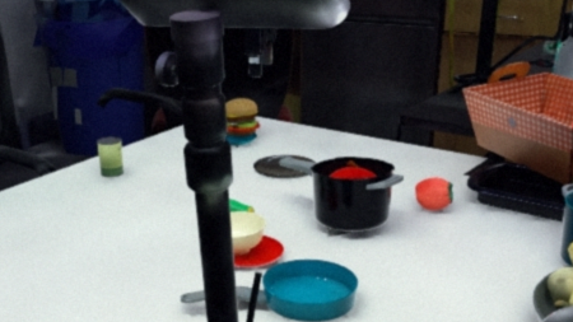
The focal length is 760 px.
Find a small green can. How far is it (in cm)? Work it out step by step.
Position in the image: (112, 154)
Edges: (108, 137), (113, 176)
Size in pixels = sqrt((113 - 108)^2 + (176 - 137)^2) = 39 px
Physical size ≈ 6.9 cm
Depth = focal length * physical size / size in pixels = 760 * 6.9 / 39 = 134.5 cm
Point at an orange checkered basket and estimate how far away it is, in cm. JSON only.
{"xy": [563, 155], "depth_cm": 113.0}
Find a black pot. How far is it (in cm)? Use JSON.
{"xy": [350, 203], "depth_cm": 104.7}
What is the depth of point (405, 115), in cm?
150.3
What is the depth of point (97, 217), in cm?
118.4
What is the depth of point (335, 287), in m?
0.938
